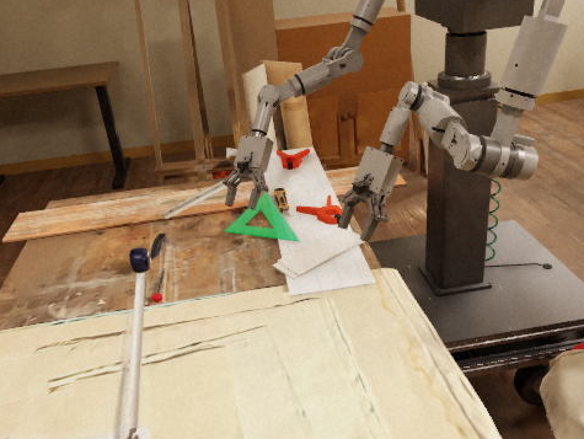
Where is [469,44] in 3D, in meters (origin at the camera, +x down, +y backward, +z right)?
(-0.428, -1.373, 0.434)

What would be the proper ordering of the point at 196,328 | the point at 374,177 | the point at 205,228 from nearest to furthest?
the point at 196,328
the point at 374,177
the point at 205,228

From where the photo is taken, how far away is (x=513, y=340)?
1520mm

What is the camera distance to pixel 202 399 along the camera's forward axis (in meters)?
1.004

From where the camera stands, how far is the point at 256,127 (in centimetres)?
161.1

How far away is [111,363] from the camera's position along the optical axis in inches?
43.99

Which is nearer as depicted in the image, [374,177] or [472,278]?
[374,177]

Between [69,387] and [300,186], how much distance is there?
94.0cm

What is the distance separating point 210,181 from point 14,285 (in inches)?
28.14

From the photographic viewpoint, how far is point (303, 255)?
1.391m

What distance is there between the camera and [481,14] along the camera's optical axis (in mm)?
1232

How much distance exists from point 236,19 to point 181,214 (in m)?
1.732

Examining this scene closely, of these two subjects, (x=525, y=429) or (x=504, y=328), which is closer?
(x=504, y=328)

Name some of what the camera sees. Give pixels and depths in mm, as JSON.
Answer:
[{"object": "paint stained wooden plank", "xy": [95, 220], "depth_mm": 1691}, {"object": "white strip", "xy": [307, 261], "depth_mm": 1365}, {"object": "green set square", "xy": [266, 207], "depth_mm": 1659}]

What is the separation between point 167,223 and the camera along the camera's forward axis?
165.7 cm

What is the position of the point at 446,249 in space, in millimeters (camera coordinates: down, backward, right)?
(85, -1612, 446)

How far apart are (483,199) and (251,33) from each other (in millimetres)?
1960

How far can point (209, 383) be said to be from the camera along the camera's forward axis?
1039mm
